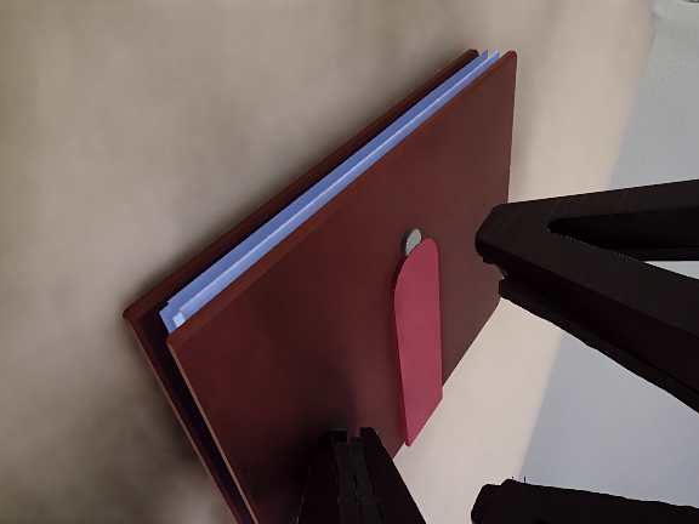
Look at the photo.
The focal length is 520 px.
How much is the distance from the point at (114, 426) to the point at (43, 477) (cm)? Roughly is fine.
~1 centimeter
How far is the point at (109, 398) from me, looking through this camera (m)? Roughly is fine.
~0.07 meters
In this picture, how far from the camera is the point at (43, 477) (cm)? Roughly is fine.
~7 centimeters
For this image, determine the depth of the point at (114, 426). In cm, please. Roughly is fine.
~7 centimeters
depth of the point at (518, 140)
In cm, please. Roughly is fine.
~18 centimeters
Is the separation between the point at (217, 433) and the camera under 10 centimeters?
yep
